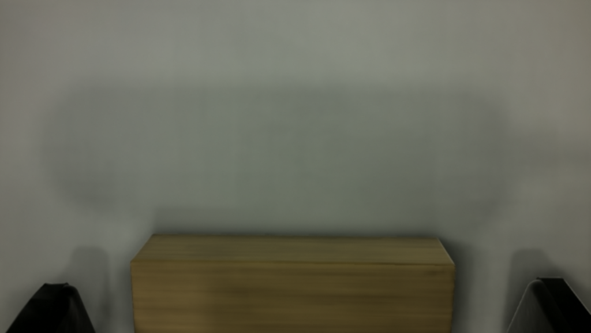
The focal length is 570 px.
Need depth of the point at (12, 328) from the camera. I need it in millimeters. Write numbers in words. Ninety-two millimetres.
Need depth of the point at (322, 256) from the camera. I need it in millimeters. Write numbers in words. One hundred three millimetres.
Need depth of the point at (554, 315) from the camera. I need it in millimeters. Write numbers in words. Ninety-four millimetres.
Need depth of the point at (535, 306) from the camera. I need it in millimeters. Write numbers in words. One hundred millimetres.
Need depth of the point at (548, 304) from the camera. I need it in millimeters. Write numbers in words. Ninety-seven millimetres.
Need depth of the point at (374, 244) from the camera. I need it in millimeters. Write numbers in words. One hundred nine millimetres.
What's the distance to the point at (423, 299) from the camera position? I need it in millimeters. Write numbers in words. One hundred one millimetres.
